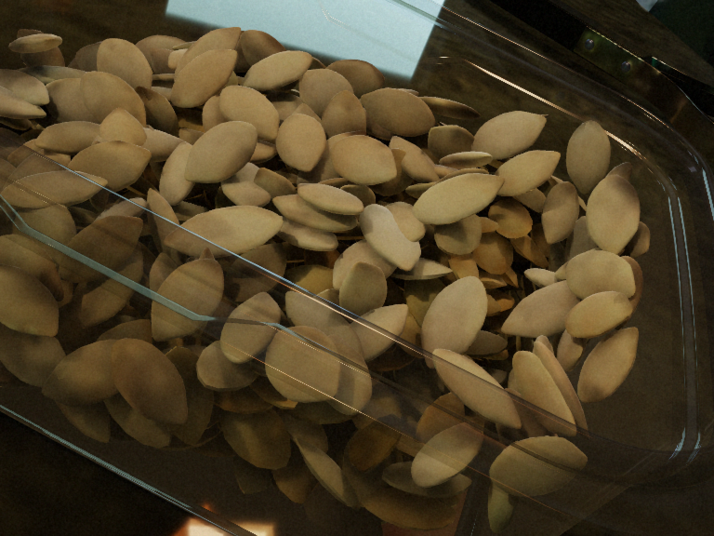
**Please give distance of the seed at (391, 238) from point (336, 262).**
roughly 0.012 meters

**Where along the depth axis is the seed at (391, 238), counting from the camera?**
It's about 0.157 meters away.

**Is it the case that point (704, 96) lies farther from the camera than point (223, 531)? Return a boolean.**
True

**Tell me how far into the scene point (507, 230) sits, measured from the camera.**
Somewhere near 0.178 meters.

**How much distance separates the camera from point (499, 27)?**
Somewhere near 0.454 meters.

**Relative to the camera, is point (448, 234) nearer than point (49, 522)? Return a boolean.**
False

